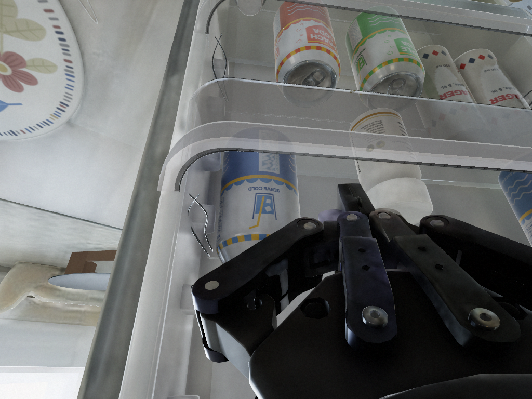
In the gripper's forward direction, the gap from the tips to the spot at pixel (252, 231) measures 0.6 in.
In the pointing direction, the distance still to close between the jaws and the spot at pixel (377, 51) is 7.4 in.
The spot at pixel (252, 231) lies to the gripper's left.
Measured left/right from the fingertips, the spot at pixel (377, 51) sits 2.2 in right.
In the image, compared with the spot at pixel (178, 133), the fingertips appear lower.
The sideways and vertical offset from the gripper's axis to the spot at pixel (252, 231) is 2.2 in left and 1.3 in down.
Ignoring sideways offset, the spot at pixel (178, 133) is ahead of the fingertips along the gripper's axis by 2.3 in.
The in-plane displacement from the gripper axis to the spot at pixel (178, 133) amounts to 4.5 in left and 0.9 in up.
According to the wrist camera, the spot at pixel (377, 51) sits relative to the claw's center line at 3.1 in up.
